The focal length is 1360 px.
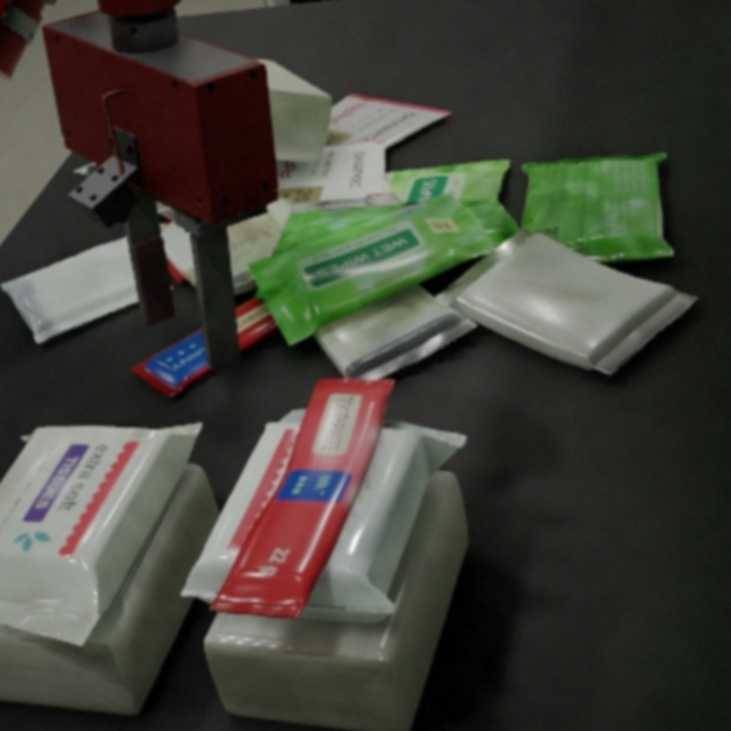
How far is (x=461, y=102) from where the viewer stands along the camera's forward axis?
3.442ft

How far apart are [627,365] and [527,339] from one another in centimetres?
5.7

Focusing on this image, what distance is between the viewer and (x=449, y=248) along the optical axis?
0.819m

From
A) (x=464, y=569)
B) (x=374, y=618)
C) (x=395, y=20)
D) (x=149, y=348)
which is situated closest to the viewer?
(x=374, y=618)

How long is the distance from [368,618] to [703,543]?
0.173 m

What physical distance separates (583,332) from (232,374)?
20.6 centimetres

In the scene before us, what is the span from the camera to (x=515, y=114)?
3.333 feet

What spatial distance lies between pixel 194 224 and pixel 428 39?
507 mm

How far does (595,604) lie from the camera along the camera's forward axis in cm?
60.8

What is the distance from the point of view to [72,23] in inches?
30.22

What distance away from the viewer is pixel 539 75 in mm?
1061

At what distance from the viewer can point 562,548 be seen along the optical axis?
640mm

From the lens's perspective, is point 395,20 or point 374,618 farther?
point 395,20

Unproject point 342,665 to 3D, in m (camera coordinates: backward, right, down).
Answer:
(-0.544, -0.009, 0.121)

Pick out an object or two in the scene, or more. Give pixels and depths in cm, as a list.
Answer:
- red toothpaste sachet [299,548]: 54.2 cm
- white flat packet [566,286]: 79.1 cm

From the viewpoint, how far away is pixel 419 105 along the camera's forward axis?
105.8cm

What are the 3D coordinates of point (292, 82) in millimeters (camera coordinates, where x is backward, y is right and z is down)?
(-989, -53, -204)
